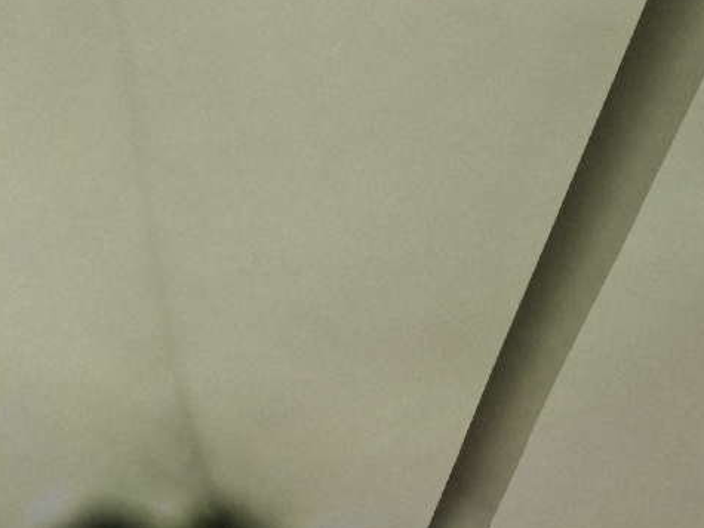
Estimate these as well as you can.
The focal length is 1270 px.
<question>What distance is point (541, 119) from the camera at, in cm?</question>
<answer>~13.0cm</answer>
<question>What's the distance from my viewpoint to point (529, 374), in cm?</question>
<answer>~15.0cm</answer>
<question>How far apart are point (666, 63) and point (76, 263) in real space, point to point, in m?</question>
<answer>~0.067m</answer>
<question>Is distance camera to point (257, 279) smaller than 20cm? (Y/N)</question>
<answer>Y</answer>
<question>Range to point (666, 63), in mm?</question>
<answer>~140mm</answer>
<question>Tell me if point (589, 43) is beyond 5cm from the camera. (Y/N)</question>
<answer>Y</answer>
